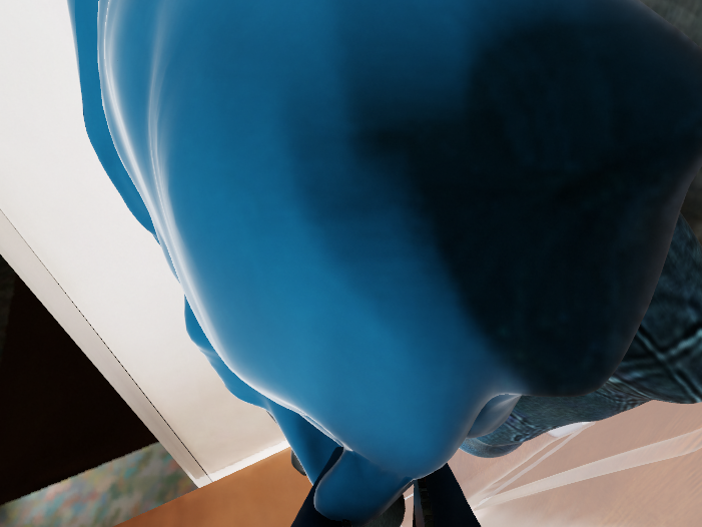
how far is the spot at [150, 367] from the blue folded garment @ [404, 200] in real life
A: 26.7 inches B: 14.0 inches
A
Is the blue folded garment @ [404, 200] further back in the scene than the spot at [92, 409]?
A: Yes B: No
B
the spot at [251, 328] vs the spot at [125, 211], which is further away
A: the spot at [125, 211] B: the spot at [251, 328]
A
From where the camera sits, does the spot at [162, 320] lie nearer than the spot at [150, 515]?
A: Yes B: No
A
